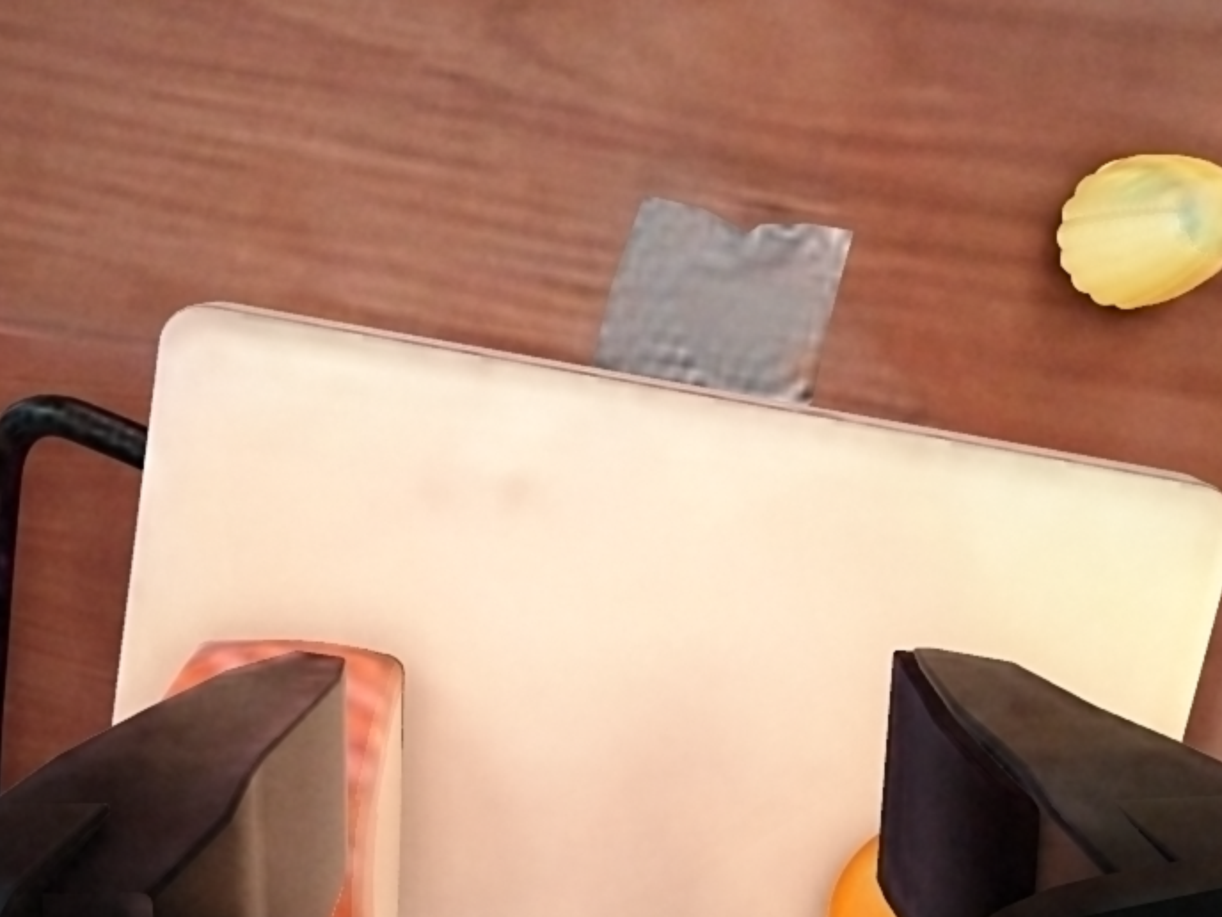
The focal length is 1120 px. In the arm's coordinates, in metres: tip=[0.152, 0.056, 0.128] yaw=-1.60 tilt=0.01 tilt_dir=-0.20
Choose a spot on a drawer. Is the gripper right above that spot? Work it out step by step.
Drawer: pixel (4, 464)
Going straight down, the gripper lands at: (615, 654)
Offset right in the image ≈ -0.114 m
Offset up in the image ≈ 0.020 m
Image right, in the arm's axes = (cos(yaw), sin(yaw)) = (cos(-1.60), sin(-1.60)) = (-0.029, -1.000)
Image up, in the arm's axes = (-sin(yaw), cos(yaw)) = (1.000, -0.029)
Move = offset right × image right + offset up × image up = -0.114 × (-0.029, -1.000) + 0.020 × (1.000, -0.029) = (0.023, 0.113) m
Target = tip + move = (0.152, 0.056) + (0.023, 0.113) = (0.175, 0.169) m
Distance to move = √(0.023² + 0.113²) = 0.115 m
Lined up (within 0.02 m)? 0.115 ≥ 0.02, so no
